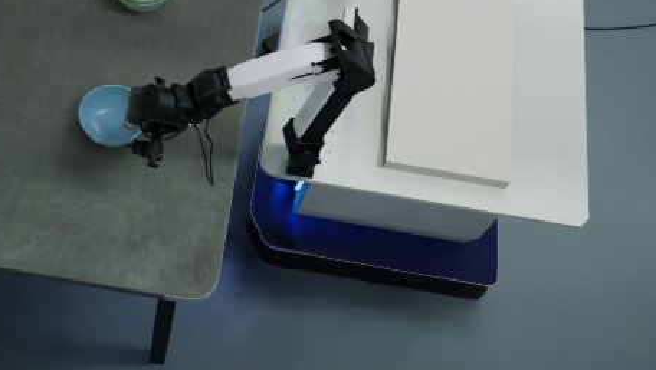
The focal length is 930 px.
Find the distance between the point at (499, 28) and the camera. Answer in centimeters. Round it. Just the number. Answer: 216
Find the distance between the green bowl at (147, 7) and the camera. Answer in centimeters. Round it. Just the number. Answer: 199
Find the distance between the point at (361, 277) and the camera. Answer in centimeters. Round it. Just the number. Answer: 264
